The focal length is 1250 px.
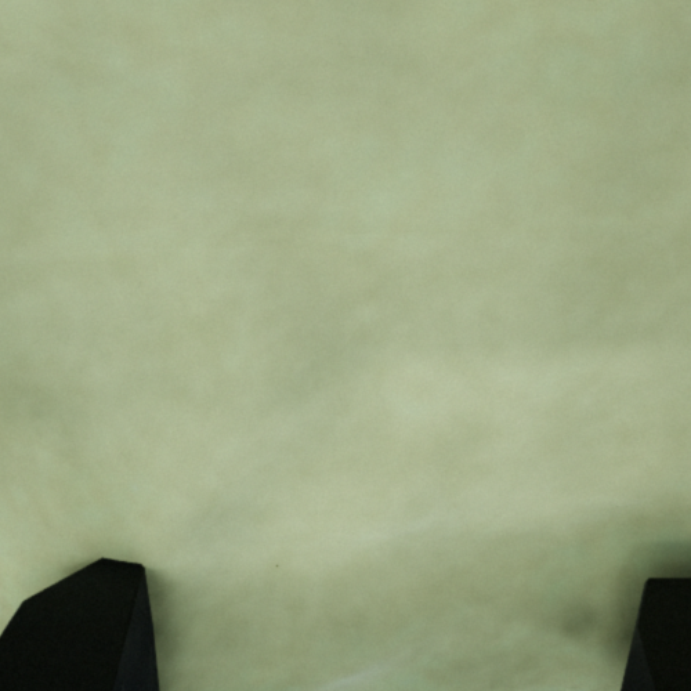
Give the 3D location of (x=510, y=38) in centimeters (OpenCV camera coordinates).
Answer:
(1.3, -2.3, 9.5)

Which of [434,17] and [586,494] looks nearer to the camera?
[434,17]

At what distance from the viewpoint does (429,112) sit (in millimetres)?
99

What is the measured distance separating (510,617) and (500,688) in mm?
12

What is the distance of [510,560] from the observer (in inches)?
5.17

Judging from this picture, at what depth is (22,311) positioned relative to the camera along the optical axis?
0.348 ft

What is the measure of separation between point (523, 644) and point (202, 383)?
0.169 feet

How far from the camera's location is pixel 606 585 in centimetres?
13.4

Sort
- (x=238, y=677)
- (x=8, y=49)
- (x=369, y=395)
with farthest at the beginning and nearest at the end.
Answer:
(x=238, y=677)
(x=369, y=395)
(x=8, y=49)

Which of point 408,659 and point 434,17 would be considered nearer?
point 434,17

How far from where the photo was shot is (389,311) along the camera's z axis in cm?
11.0

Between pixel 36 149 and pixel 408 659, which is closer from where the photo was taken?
pixel 36 149

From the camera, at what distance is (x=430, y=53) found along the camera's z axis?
3.78 inches

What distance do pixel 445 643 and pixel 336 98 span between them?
66 mm

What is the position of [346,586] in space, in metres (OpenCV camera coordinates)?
(0.000, 0.025, 0.129)

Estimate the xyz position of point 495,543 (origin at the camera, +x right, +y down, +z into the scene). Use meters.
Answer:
(0.016, 0.021, 0.129)

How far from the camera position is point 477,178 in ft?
0.34

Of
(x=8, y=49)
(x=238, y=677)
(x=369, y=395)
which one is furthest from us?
(x=238, y=677)

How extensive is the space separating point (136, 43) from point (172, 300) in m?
0.02

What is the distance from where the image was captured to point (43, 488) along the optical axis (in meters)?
0.12

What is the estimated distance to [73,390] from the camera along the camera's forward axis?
11.1 cm
